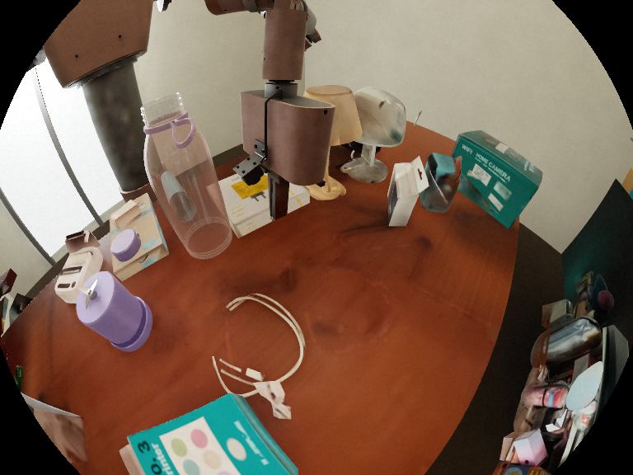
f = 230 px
d(the clear plastic bottle at column 180, row 185, the spot at column 229, row 453) (cm) = 24.9
measured distance the teal grey rounded block at column 442, row 176 to the spot at column 274, row 98 (cm) = 27.3
camera depth of the clear plastic bottle at column 180, row 185 (cm) = 20.3
direct distance the spot at column 376, row 110–the spot at column 274, row 185 (cm) = 19.3
depth separation the spot at column 197, row 467 to the teal grey rounded block at column 442, row 176 (cm) = 22.2
the spot at column 274, row 185 z distance from camera (cm) = 28.5
